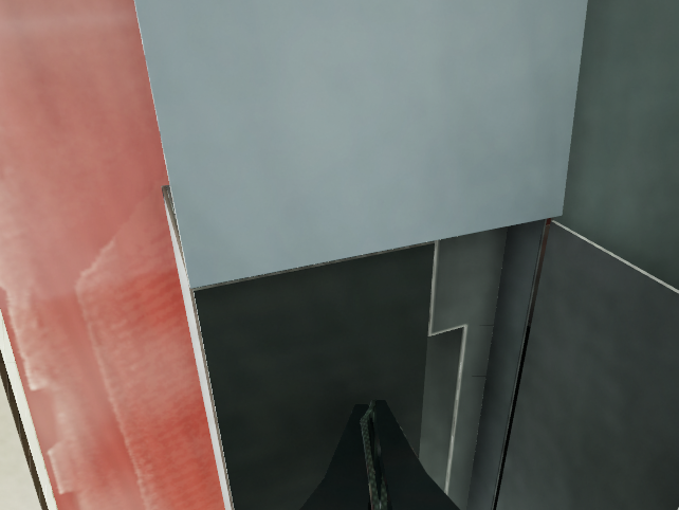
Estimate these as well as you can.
Q: Can you tell how far pixel x=259, y=90 is from the camera in centimetres? A rough figure will do. Format: JSON
A: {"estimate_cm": 9}
Q: Could you work out the distance between pixel x=570, y=187 and pixel x=259, y=90 in centimetres? A rough figure will do. Format: JSON
A: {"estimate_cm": 10}
Q: How far is pixel x=546, y=127 from me, looking through this camera in centimetres? A rough figure will do. Format: JSON
A: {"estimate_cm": 11}
Q: depth of pixel x=246, y=495
Answer in centimetres. A rough figure will do. Format: JSON
A: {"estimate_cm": 12}
Q: Find the distance between pixel x=570, y=187 and the camera. Answer in centimetres. A rough figure will do. Format: JSON
A: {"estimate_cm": 14}
